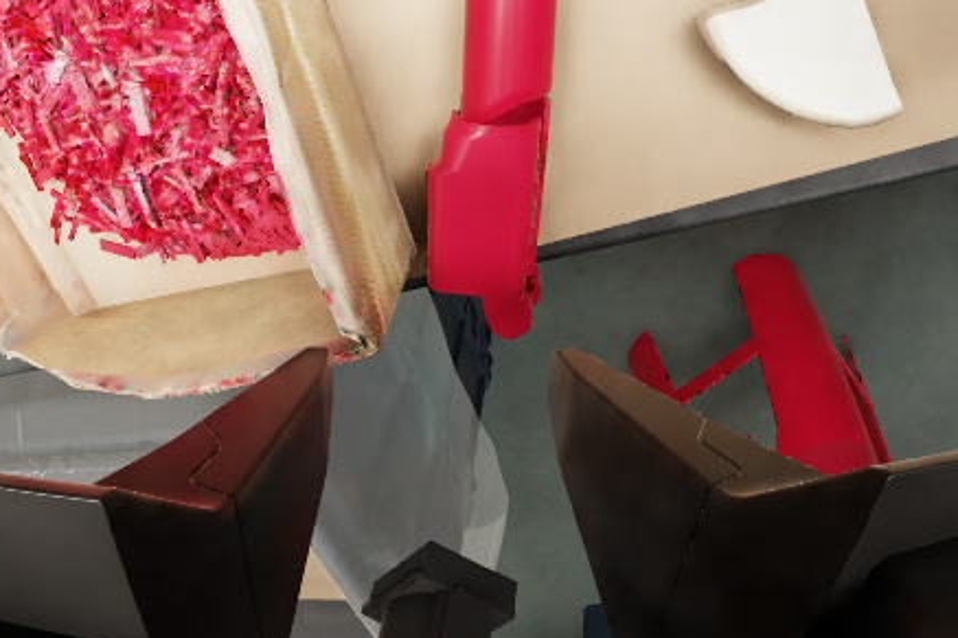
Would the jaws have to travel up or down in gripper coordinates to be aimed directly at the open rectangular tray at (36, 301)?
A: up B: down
B: down
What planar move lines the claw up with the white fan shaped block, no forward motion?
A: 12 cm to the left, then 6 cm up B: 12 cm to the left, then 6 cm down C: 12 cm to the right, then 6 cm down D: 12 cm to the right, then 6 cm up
D: 12 cm to the right, then 6 cm up
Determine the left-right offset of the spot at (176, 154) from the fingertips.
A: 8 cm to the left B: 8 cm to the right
A: 8 cm to the left
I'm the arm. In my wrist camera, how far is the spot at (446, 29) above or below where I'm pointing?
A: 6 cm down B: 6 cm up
B: 6 cm up
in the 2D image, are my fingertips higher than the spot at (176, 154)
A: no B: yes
A: no
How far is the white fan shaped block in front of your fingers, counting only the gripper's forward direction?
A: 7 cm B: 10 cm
A: 7 cm
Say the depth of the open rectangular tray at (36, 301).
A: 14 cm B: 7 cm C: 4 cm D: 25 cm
D: 25 cm
